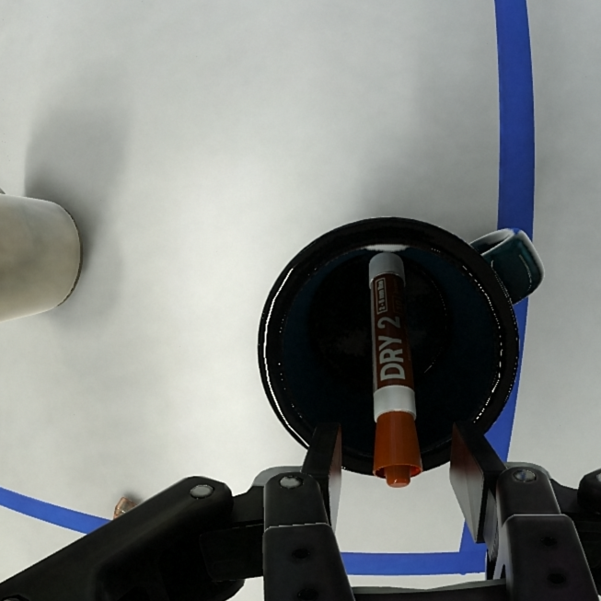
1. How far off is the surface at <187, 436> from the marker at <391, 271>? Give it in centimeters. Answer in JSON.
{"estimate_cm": 17.6}
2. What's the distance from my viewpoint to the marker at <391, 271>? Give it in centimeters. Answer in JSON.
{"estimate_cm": 20.5}
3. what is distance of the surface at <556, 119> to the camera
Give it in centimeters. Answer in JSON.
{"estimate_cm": 21.7}
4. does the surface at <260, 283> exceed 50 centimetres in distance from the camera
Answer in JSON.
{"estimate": false}
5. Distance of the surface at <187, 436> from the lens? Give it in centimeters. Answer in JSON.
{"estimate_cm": 27.1}
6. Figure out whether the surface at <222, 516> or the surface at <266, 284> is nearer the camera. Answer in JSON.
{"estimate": "surface at <222, 516>"}
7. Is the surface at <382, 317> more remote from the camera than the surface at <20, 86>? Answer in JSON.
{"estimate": false}
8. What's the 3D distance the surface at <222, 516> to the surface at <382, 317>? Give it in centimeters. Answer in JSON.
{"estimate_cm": 12.7}
